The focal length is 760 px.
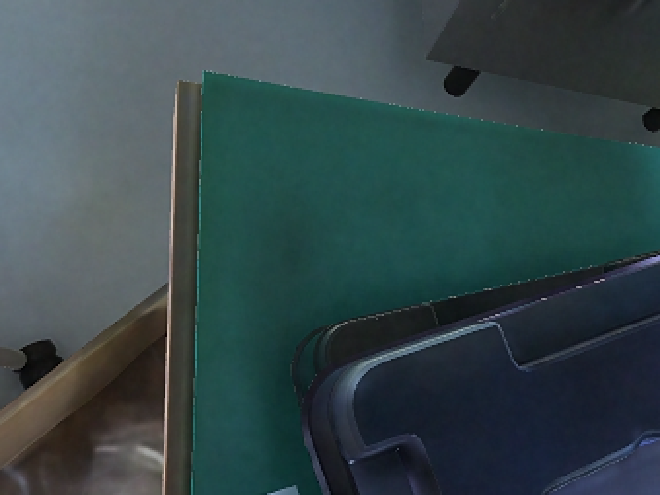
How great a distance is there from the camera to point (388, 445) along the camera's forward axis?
0.12m

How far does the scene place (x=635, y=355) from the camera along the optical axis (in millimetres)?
135

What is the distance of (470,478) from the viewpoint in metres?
0.12

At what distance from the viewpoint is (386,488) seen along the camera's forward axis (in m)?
0.12

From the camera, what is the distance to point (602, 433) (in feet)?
0.42

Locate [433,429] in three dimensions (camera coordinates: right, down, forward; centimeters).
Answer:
(1.7, 3.0, 12.2)

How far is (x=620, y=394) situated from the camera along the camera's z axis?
0.432 feet

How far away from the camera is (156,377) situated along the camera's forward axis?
720mm

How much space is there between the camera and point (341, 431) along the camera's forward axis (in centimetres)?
12.3

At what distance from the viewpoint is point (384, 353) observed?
13.1 cm

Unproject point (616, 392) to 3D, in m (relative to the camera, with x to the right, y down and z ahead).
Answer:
(0.053, 0.027, 0.132)

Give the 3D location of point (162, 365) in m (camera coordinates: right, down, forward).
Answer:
(-0.148, 0.110, 0.717)
